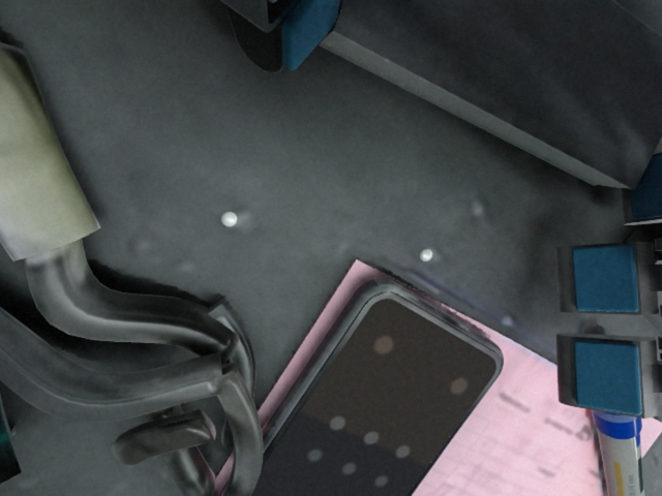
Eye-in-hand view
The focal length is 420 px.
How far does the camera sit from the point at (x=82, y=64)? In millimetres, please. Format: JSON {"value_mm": 123}
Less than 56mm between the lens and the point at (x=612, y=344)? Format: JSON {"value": false}
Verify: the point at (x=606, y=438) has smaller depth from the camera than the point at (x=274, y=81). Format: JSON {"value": false}
